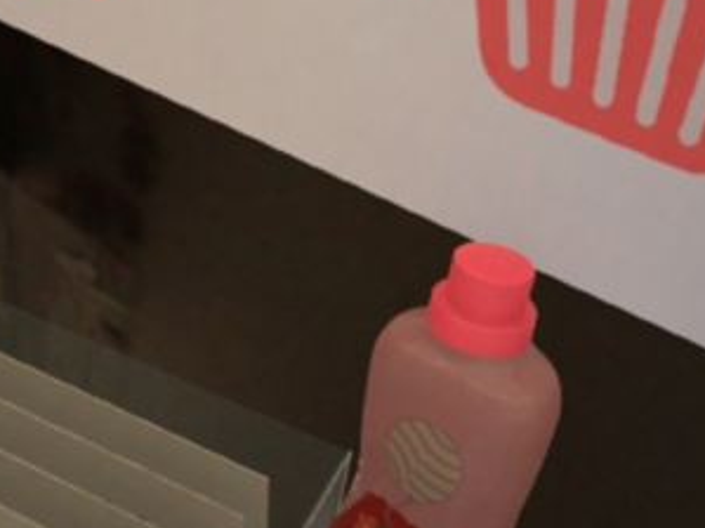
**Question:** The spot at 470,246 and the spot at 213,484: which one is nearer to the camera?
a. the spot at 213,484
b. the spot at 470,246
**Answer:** a

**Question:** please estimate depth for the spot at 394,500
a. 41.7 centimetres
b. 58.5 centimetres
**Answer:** b

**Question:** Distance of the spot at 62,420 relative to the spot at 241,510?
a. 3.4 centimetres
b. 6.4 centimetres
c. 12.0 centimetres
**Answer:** b

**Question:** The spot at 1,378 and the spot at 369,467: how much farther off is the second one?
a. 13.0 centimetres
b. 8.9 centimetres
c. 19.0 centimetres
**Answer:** b

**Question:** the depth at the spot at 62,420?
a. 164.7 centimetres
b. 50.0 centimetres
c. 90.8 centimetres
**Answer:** b

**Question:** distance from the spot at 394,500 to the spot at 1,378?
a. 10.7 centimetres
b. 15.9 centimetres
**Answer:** b

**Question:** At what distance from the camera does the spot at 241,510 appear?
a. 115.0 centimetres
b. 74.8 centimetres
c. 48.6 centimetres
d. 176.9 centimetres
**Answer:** c

